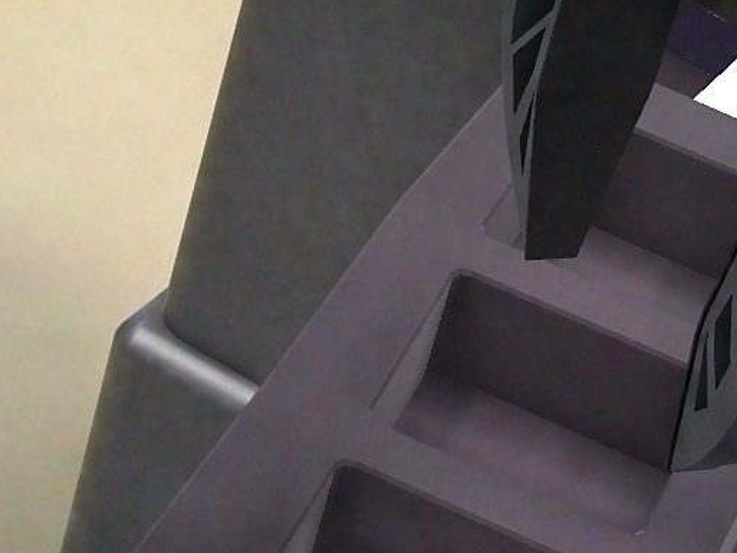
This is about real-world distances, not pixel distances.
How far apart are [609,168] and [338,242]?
0.383 metres

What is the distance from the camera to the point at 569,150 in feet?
2.346

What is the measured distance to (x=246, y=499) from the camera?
0.732m

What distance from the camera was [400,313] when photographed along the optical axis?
0.791m

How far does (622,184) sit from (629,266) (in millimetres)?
19

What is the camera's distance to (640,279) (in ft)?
2.859

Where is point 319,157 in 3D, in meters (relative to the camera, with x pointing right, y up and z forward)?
(-0.014, 0.035, 1.091)

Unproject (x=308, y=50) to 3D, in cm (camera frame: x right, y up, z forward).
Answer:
(-1.7, 6.5, 107.7)

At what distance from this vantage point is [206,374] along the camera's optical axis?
1.144 m

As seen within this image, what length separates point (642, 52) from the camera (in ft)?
2.325

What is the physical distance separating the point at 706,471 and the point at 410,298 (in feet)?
0.246

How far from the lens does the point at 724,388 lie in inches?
25.76

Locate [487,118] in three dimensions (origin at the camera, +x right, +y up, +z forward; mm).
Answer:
(27, 36, 857)

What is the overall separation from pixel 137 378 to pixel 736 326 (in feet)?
1.715

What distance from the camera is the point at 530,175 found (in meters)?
0.715

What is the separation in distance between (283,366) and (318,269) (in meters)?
0.342

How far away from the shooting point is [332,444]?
0.751 metres

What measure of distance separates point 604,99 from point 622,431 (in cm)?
12.3
